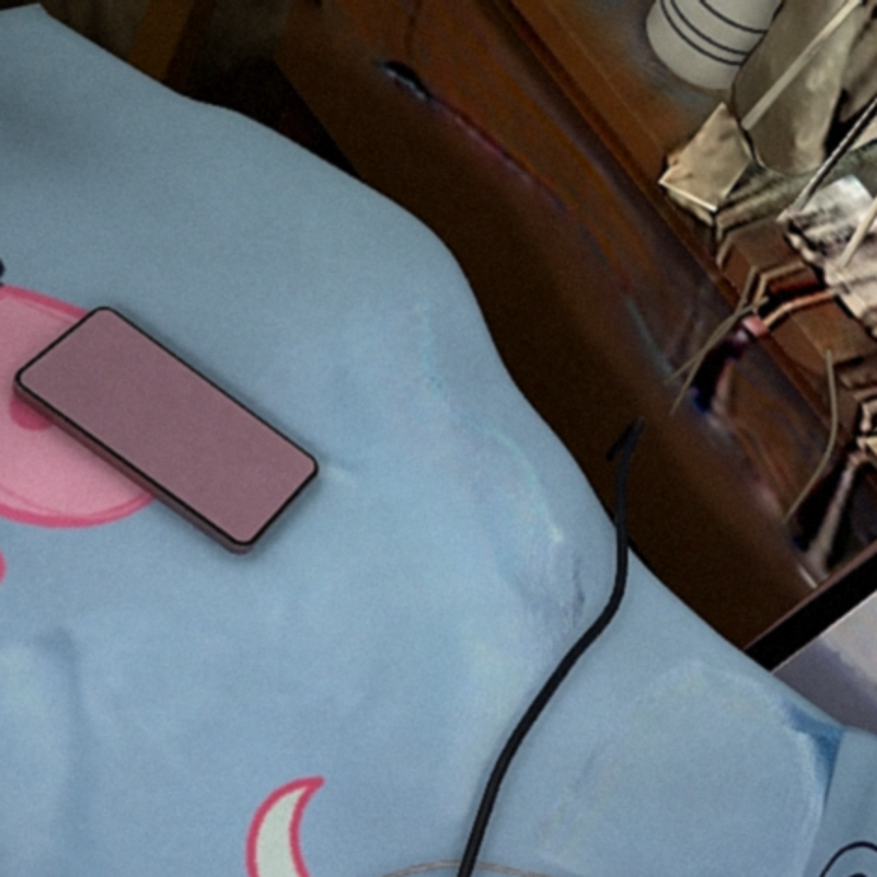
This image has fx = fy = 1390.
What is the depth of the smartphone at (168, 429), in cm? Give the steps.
Physical size ≈ 14.1 cm
Edge pixels: (52, 343), (283, 515)
Size in pixels = sqrt((283 - 52)^2 + (515 - 343)^2) = 288 px
Distance = focal length * physical size / size in pixels = 1390 * 14.1 / 288 = 68.1 cm
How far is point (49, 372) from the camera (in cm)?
68.3
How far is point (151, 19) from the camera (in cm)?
128.7
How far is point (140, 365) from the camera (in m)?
0.709
